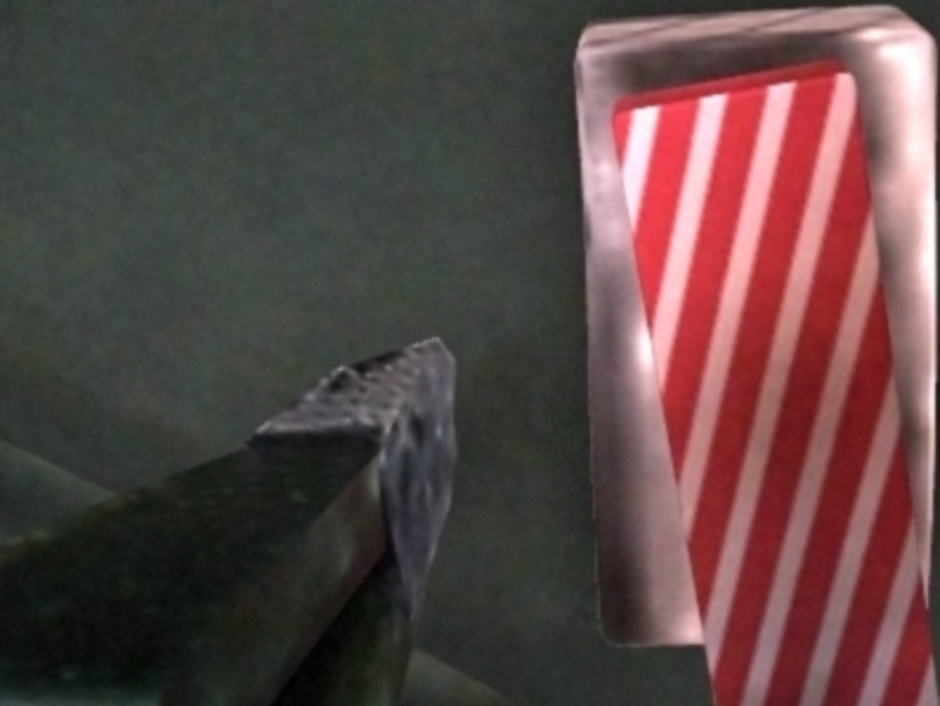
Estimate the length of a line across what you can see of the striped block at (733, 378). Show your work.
Actual span ≈ 3.7 cm
Endpoints: (590, 384), (934, 370)
Span in pixels = √((934 - 590)² + (384 - 370)²) = 344 px
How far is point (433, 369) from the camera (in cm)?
13.4
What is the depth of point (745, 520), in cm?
13.9
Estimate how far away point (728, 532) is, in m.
0.140
